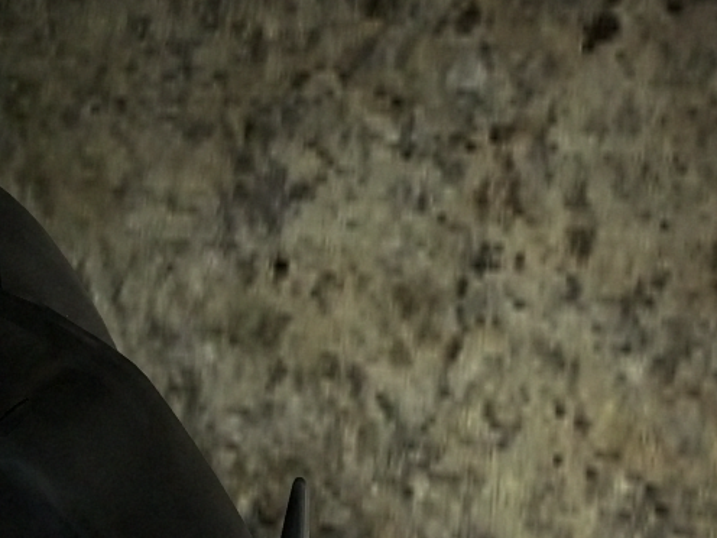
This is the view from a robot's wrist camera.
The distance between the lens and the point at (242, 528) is 5.4 inches.
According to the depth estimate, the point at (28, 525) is 4.4 inches from the camera.
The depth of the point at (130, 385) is 5.3 inches.
